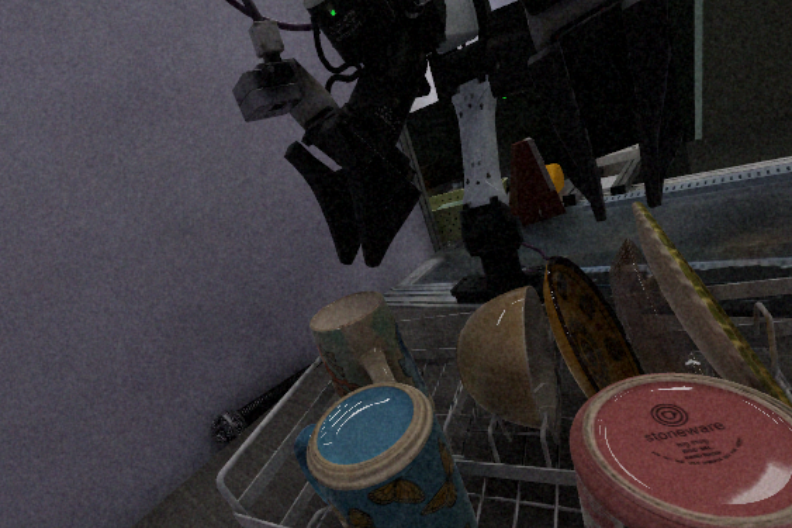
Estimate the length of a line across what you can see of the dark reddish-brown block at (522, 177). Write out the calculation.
Real size: about 20.1 cm
Edge pixels: (510, 149), (542, 221)
Size in the image = sqrt((542 - 510)^2 + (221 - 149)^2) = 79 px
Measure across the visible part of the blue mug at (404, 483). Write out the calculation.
Real size: about 7.8 cm
Edge pixels: (337, 517), (454, 459)
Size in the image = sqrt((454 - 337)^2 + (517 - 459)^2) = 131 px
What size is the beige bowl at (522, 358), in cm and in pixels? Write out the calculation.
Real size: about 9.7 cm
Edge pixels: (494, 298), (515, 423)
Size in the image = sqrt((515 - 494)^2 + (423 - 298)^2) = 127 px
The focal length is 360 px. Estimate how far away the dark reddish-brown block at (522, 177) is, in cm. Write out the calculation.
Distance from the camera = focal length * real size / size in the image = 360 * 20.1 / 79 = 91.6 cm
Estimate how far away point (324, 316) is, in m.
0.344
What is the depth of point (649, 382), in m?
0.170
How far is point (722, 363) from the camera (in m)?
0.174
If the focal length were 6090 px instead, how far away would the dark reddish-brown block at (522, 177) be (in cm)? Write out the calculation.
Distance from the camera = focal length * real size / size in the image = 6090 * 20.1 / 79 = 1549.5 cm
